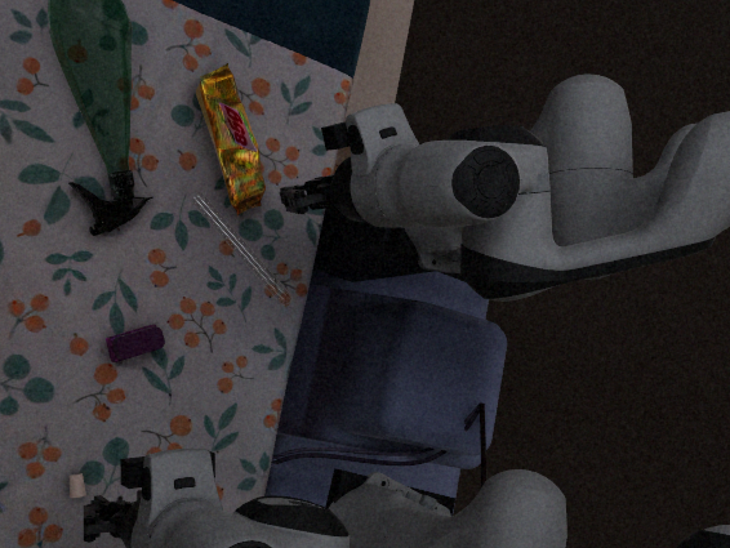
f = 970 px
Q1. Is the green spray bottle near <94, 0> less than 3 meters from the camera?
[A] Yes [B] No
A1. A

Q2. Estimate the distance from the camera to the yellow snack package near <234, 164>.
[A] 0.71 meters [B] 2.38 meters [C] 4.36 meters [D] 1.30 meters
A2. D

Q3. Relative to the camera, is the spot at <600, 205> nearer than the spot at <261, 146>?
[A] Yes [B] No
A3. A

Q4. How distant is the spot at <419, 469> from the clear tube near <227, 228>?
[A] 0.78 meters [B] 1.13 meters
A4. A

